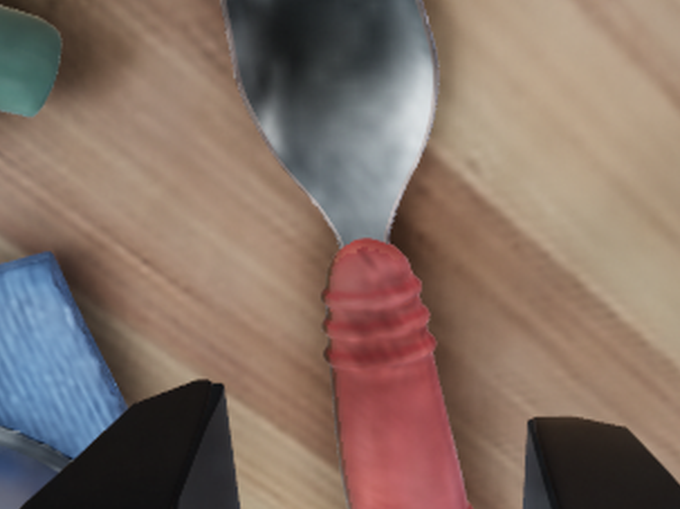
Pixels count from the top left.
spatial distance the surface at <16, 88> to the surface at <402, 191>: 6 cm.
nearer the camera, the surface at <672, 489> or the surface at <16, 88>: The surface at <672, 489>.
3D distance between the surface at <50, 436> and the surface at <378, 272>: 7 cm.
